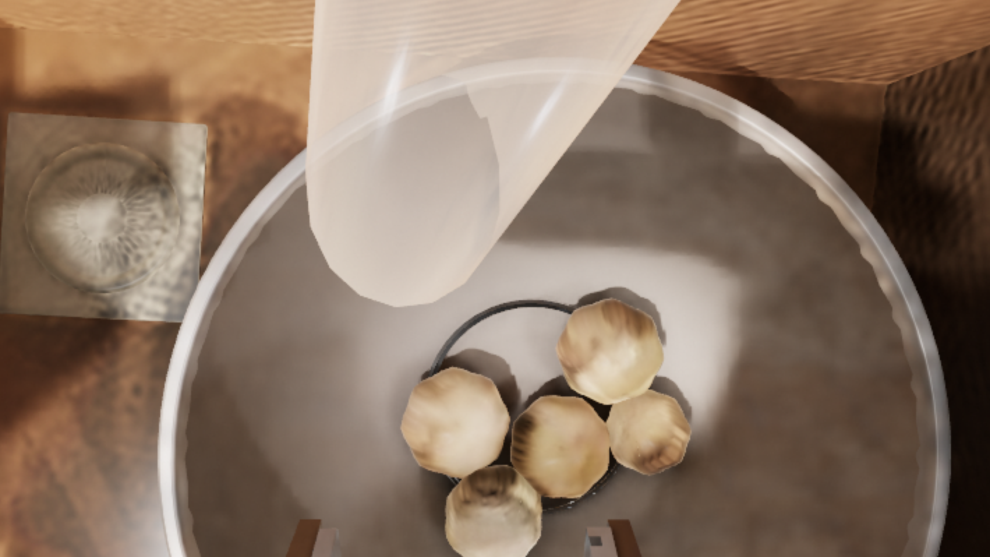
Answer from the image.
### Distance from the jaw tips to the spot at pixel (x=775, y=70) along the approach axis?
A: 109.1 cm B: 53.5 cm C: 26.2 cm
C

### Quick check: fingertips to the spot at pixel (x=340, y=352), along the approach axis, how far?
A: 9.8 cm B: 5.4 cm C: 31.8 cm D: 17.6 cm
D

### Where does the spot at pixel (x=775, y=70) sit laterally compared with the fingertips?
A: 15.1 cm to the right B: 15.1 cm to the left
A

### Which way is the spot at pixel (x=340, y=352), left or right of the gripper jaws?
A: right B: left
B

